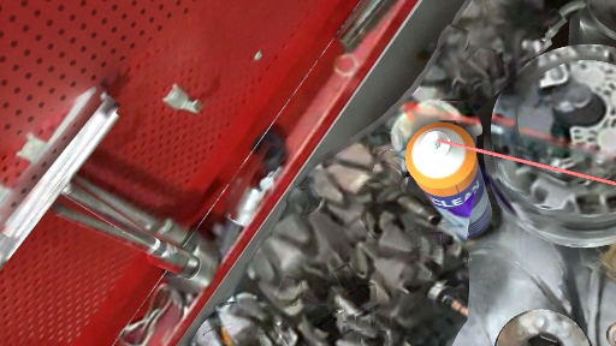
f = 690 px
The point at [501, 188] from the aerosol can at [440, 166], distance?
Answer: 4.0 inches
Compute the norm of the vector from the point at [522, 186] to the point at [516, 114].
Answer: 2.4 inches
Estimate the distance from the camera to the aerosol can at [440, 166].
Answer: 21.0 inches
For the log: distance between the point at [445, 142] and the point at [555, 96]?
Answer: 4.3 inches
checking depth order, the point at [445, 142] or the point at [501, 188] nearer the camera?
Answer: the point at [445, 142]
What is the true 3D distance from the point at [599, 139] to the point at [446, 126]?
Answer: 4.6 inches
